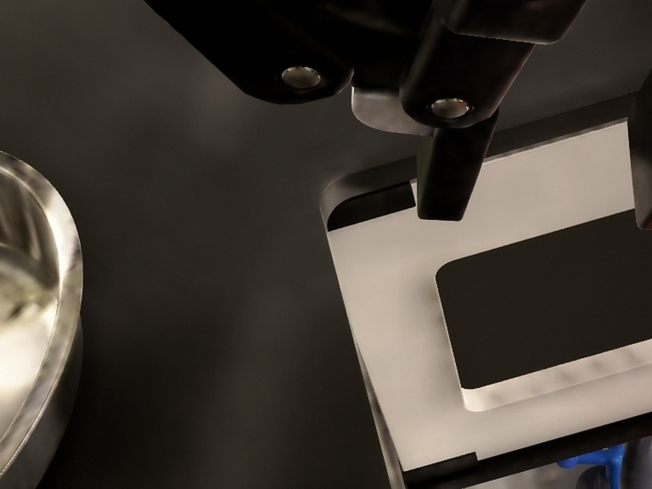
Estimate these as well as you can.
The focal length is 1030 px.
[request] How far is it from the spot at [250, 53] over to the spot at [471, 401] (cm)? Tell me briefly.
[reply] Around 24.4 cm.
[request] What's the depth to the spot at [379, 104] (cm)? Answer in a sentence.
[reply] I'd say 13.5 cm.
[request] how far away is the spot at [522, 438] from the camera in this shot
In cm, please. Answer in a sentence.
[reply] It's roughly 35.6 cm from the lens.
[request] i need the depth for the spot at [250, 53]
In cm, please. Answer in a sentence.
[reply] It's 11.3 cm away.
[request] Say the depth of the spot at [398, 47]. In cm, please. Tell me briefly.
[reply] Depth: 12.1 cm.
